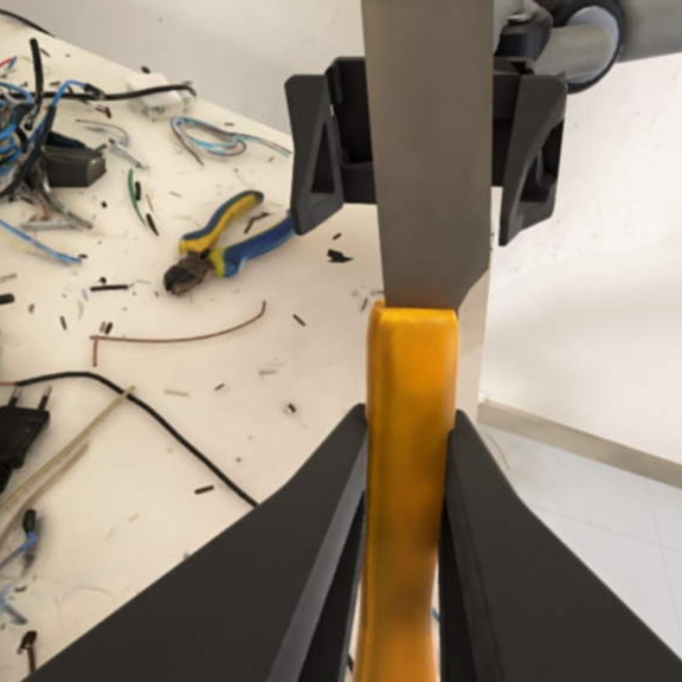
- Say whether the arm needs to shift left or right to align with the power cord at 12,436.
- Left.
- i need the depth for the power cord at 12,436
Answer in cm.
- About 32.7 cm.
